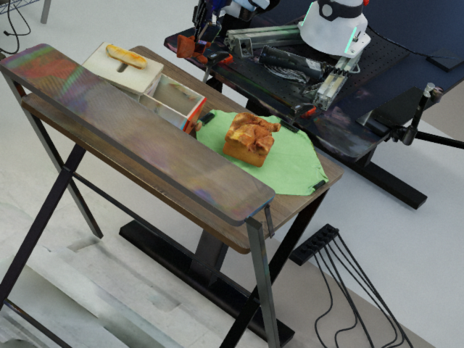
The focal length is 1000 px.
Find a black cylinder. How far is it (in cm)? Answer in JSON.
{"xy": [270, 54], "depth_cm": 257.6}
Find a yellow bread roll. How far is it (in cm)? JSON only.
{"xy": [130, 61], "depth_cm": 222.6}
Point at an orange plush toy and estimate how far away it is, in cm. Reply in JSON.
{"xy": [189, 46], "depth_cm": 219.4}
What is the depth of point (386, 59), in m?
2.838
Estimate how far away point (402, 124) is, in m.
2.611
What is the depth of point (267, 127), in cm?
228.2
